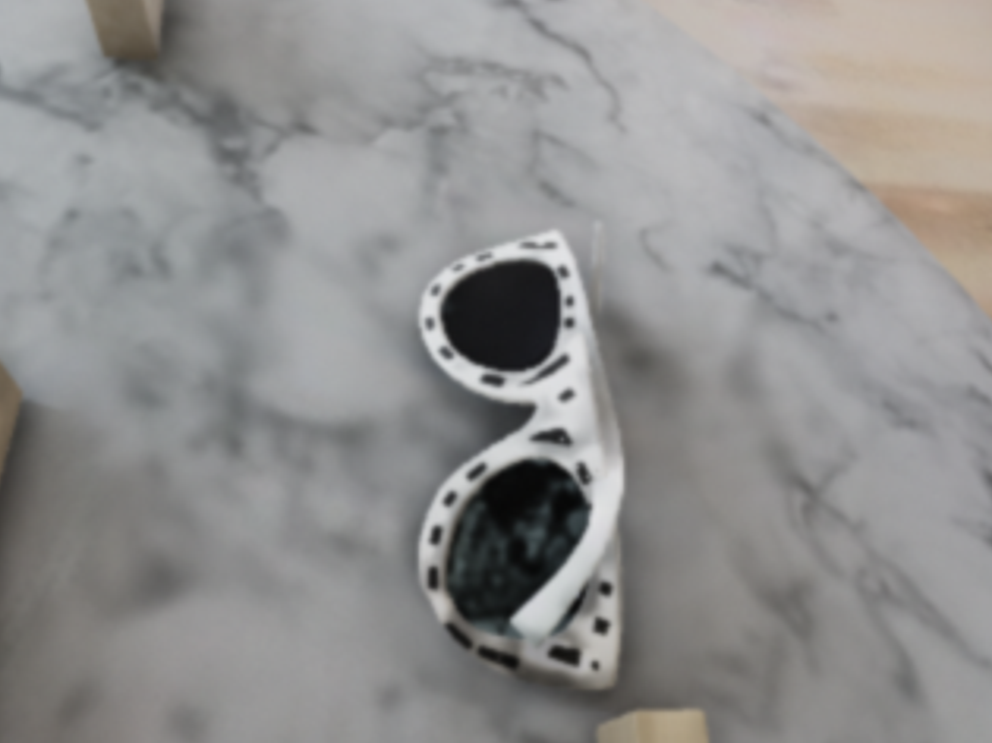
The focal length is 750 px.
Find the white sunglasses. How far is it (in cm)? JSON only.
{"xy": [527, 568], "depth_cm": 16.7}
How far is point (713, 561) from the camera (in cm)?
19.0
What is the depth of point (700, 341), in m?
0.226
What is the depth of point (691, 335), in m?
0.227
